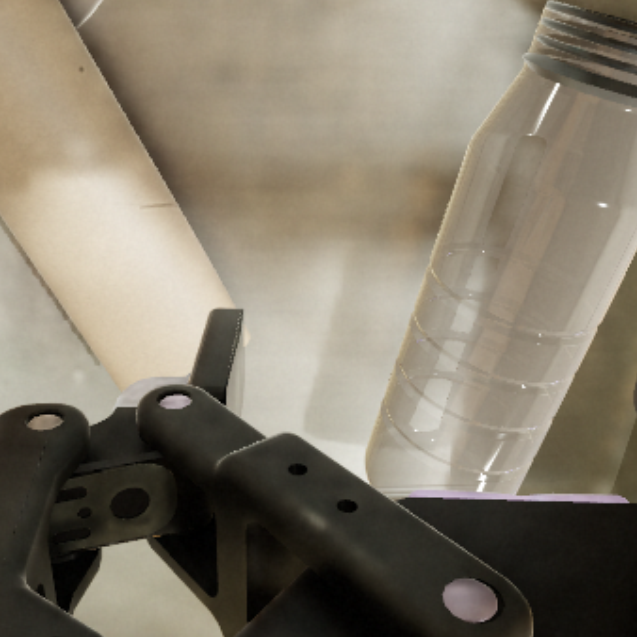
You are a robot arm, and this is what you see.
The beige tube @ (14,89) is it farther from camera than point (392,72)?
No

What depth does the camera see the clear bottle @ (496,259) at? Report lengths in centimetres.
Roughly 24.6 centimetres

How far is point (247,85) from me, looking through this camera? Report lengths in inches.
Roughly 10.6 inches

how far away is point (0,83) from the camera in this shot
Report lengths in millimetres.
Roughly 227 millimetres

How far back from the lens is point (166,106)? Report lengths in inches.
Roughly 10.7 inches

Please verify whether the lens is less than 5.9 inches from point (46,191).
No

